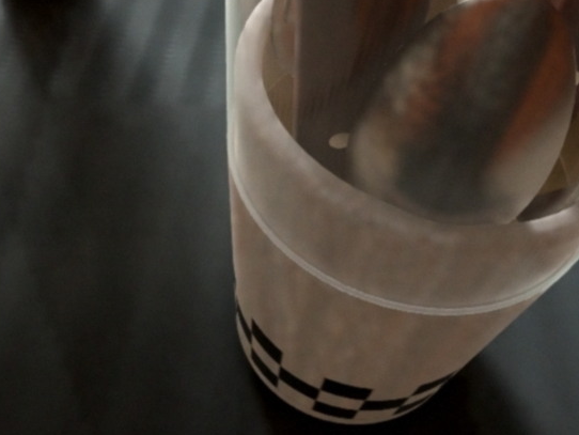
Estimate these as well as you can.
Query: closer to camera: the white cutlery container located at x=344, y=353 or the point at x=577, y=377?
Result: The white cutlery container located at x=344, y=353
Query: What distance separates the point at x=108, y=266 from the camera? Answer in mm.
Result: Around 263 millimetres
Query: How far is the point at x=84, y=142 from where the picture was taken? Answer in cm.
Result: Around 30.6 centimetres
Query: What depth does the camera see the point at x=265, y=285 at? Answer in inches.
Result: Around 6.1 inches
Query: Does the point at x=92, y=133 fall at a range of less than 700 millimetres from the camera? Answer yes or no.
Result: Yes
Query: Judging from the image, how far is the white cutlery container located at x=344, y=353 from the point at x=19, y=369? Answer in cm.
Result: Around 15.7 centimetres
